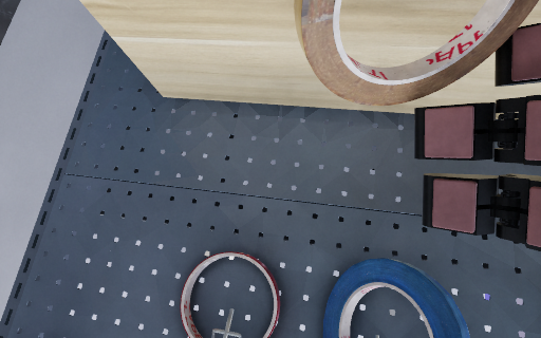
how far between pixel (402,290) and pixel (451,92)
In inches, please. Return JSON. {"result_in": 6.9}
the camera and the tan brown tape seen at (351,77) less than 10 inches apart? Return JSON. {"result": true}
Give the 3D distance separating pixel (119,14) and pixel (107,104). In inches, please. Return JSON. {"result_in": 6.7}
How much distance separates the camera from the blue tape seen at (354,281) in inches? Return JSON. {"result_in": 10.6}
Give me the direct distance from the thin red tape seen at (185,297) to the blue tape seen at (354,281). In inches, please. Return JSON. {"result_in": 5.9}
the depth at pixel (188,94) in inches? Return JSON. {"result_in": 14.5}
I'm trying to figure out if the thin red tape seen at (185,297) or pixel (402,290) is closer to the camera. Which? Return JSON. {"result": "pixel (402,290)"}
